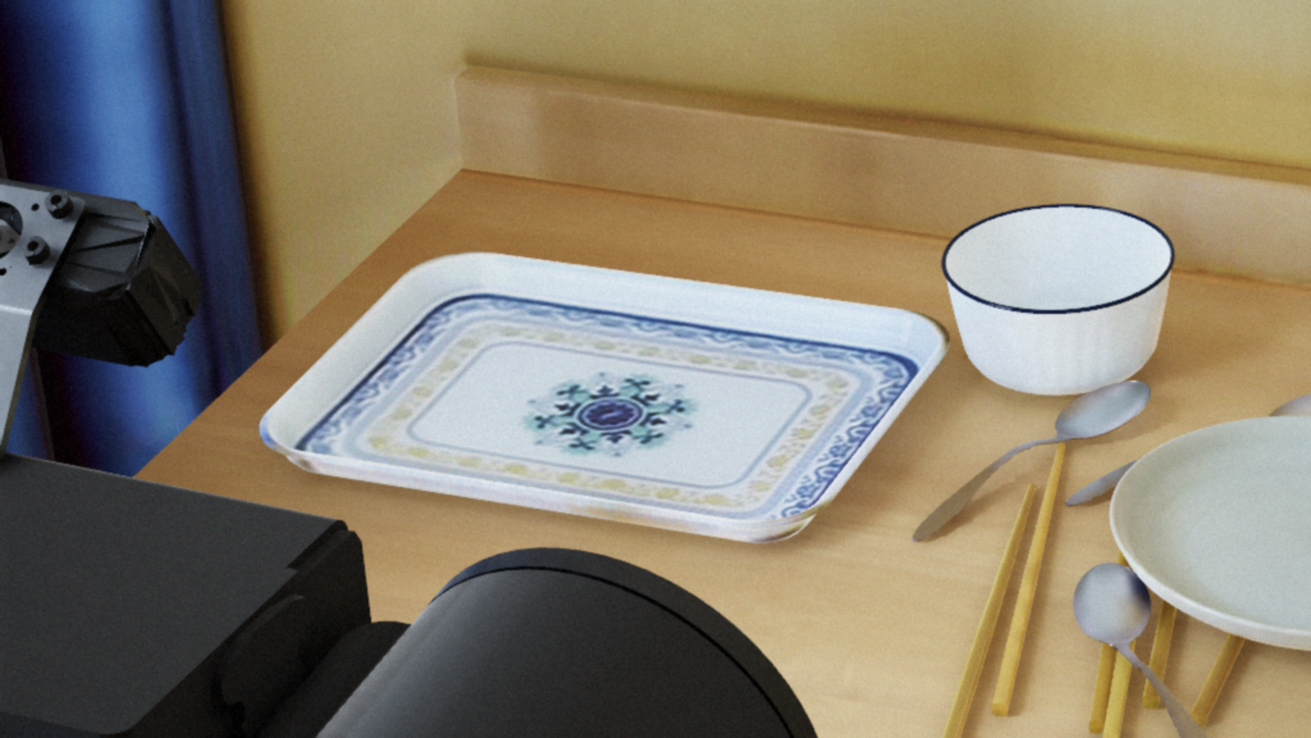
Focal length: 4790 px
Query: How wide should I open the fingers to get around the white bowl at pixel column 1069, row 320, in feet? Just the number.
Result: 0.3
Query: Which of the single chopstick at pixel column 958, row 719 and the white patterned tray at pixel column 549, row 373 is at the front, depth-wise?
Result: single chopstick
